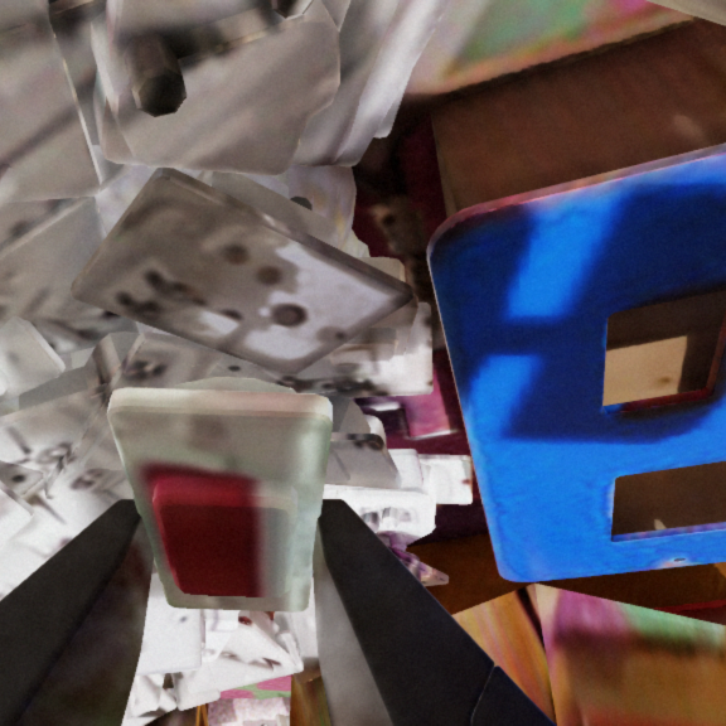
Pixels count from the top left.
**Question:** Still short of the socket near column 246, row 262 after the jaws advance 2 centimeters straight ahead?
**Answer:** Yes

**Question:** How much left-right adjustment before the fingers are lined up with the socket near column 246, row 262 (centimetres)? Reply in plain English.
**Answer:** Best guess: 0.1 centimeters to the left.

